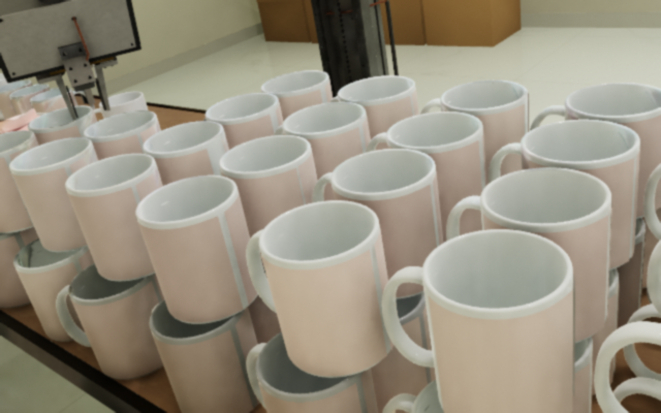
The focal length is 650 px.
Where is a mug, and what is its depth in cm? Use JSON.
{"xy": [334, 269], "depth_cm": 41.0}
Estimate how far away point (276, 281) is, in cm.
43.0
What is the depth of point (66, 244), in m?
0.69
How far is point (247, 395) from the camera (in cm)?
56.3
